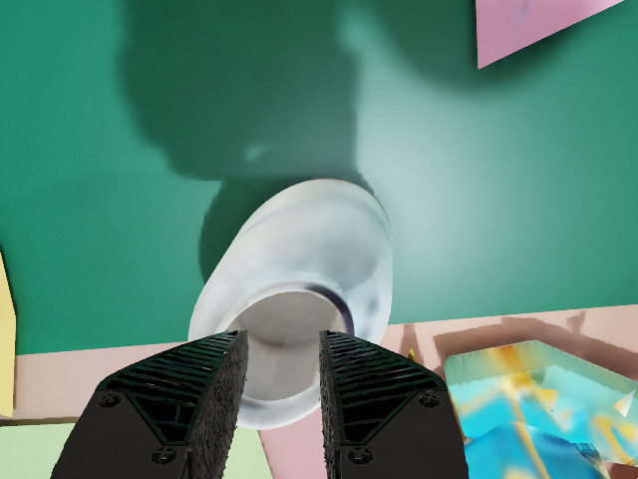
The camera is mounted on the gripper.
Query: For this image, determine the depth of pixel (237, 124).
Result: Approximately 11.1 in.
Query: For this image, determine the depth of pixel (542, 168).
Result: Approximately 11.2 in.
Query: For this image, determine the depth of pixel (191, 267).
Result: Approximately 11.9 in.
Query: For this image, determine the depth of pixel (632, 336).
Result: Approximately 12.2 in.
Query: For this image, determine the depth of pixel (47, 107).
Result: Approximately 11.0 in.
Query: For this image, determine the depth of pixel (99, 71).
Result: Approximately 10.8 in.
